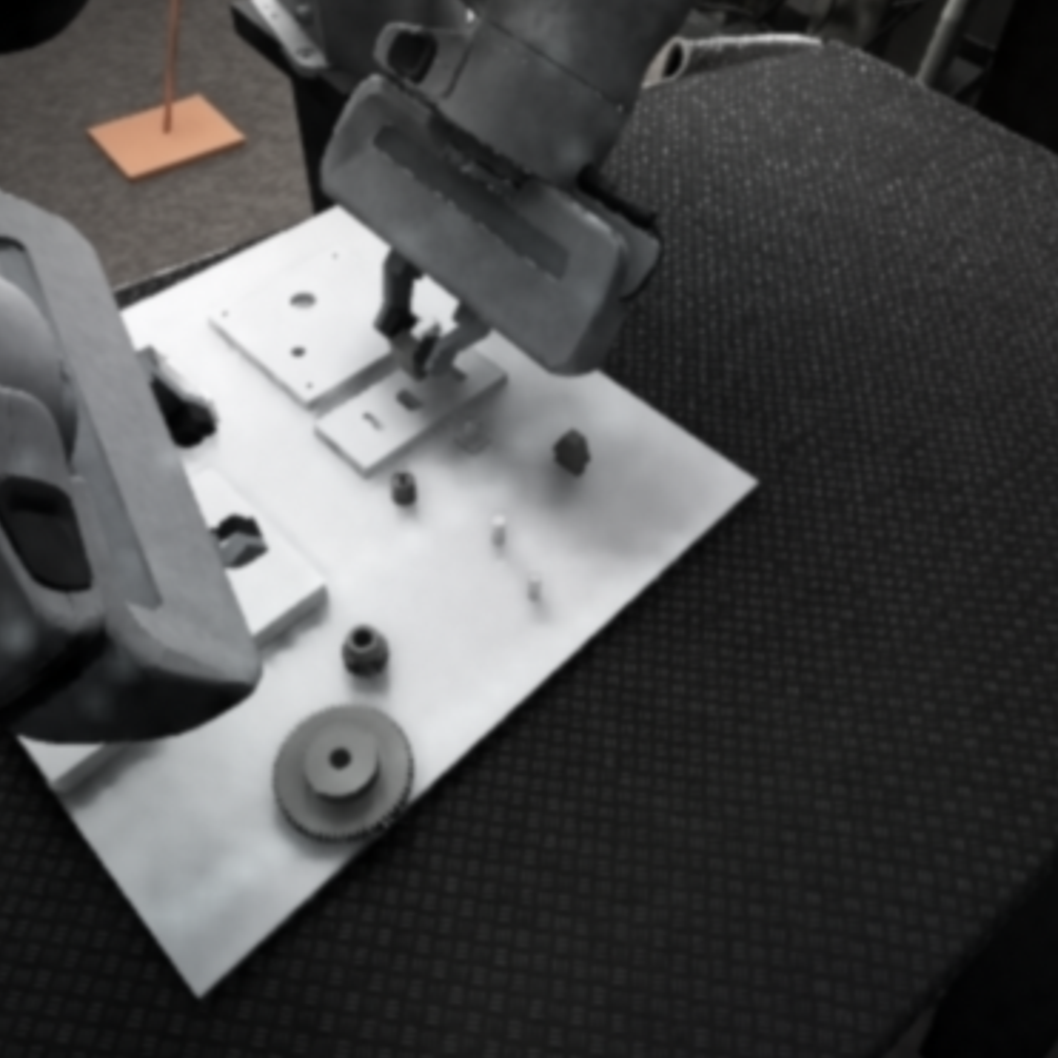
Width-wise, the large grey gear at pixel column 329, row 817 comes in at 6.1 centimetres.
